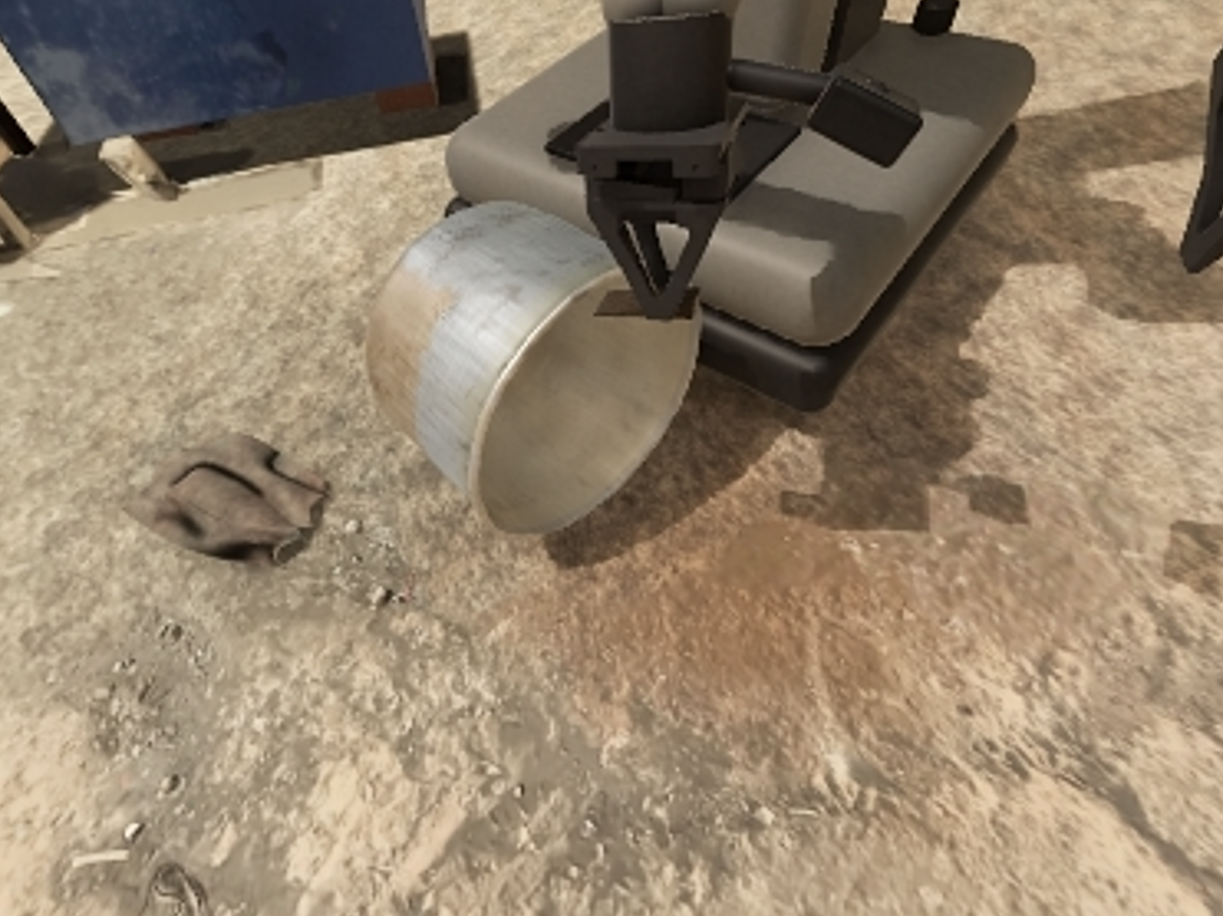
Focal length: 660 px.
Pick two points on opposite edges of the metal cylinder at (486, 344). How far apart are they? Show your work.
Physical size ~ 29.4 cm
Edge pixels: (385, 273), (645, 455)
Size in the image = sqrt((645 - 385)**2 + (455 - 273)**2) = 317 px
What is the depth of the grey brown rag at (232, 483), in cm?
69.6
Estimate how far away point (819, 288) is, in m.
0.518
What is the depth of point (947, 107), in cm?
62.6
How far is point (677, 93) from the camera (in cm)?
29.2
